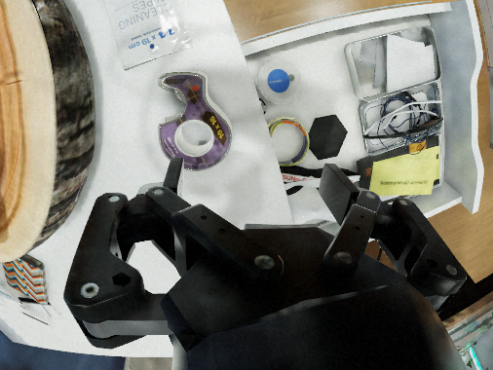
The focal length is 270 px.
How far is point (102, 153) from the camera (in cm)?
23.6
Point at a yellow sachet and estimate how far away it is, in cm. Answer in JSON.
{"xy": [422, 173], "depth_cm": 34.2}
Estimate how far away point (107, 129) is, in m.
0.23
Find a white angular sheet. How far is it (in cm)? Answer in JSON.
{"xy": [415, 62], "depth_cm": 28.0}
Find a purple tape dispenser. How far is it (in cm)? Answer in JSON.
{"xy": [194, 157], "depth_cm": 20.4}
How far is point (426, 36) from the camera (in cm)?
27.0
